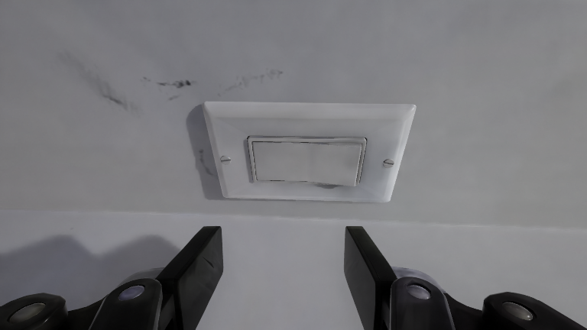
<question>Would you say pixel (493, 192) is behind pixel (323, 305), depth-wise, from the camera's view? Yes or no?</question>
<answer>Yes.</answer>
<question>What's the depth of the light switch rocker at (333, 166) in this frame? (Unit: cm) Answer in a sentence.</question>
<answer>From the viewpoint of this photo, the light switch rocker at (333, 166) is 14.6 cm away.</answer>
<question>From the camera's point of view, how much farther is pixel (520, 186) than pixel (384, 133)? (Unit: cm) Answer in a sentence.</question>
<answer>Pixel (520, 186) sits deeper in the scene than pixel (384, 133), by 2.1 cm.</answer>
<question>Camera-to-pixel (98, 305) range? (Unit: cm) Answer in a sentence.</question>
<answer>Pixel (98, 305) appears at a camera distance of 6.1 cm.</answer>
<question>Looking at this photo, what's the depth of pixel (536, 228)? (Unit: cm) Answer in a sentence.</question>
<answer>Seen from the camera, pixel (536, 228) lies at a depth of 17.6 cm.</answer>
<question>I need to know: is pixel (435, 192) over 40 cm from the camera? Yes or no?</question>
<answer>No.</answer>
